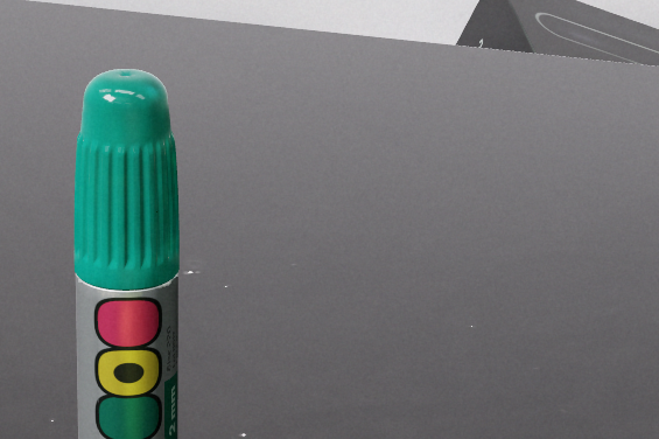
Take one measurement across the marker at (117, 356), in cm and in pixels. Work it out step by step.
Real span ~ 1.7 cm
Opposite edges: (77, 356), (178, 356)
Apparent span = 178 - 77 = 101 px
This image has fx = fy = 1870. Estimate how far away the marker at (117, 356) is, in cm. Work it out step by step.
Depth = focal length * real span / apparent span = 1870 * 1.7 / 101 = 31.5 cm
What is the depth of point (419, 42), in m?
0.748
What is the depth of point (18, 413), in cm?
44.5
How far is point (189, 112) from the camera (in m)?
0.660
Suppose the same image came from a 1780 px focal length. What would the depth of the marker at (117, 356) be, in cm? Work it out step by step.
Depth = focal length * real span / apparent span = 1780 * 1.7 / 101 = 30.0 cm
